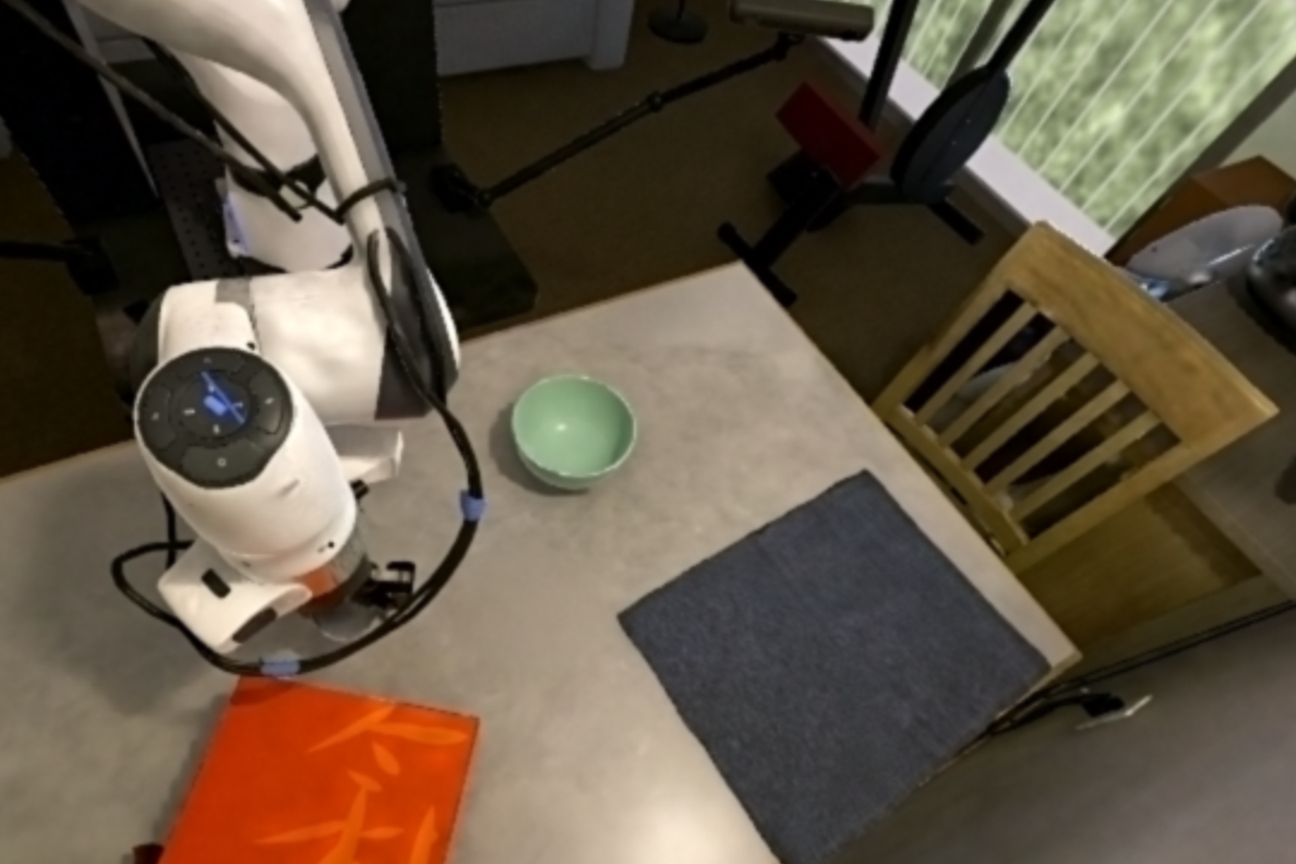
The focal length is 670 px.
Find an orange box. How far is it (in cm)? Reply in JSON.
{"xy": [289, 788], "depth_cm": 54.8}
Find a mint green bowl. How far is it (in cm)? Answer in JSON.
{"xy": [584, 433], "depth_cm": 88.1}
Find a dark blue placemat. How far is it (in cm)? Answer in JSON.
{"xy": [819, 740], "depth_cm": 73.0}
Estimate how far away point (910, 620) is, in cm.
81.9
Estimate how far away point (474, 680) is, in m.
0.713
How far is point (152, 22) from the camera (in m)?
0.337
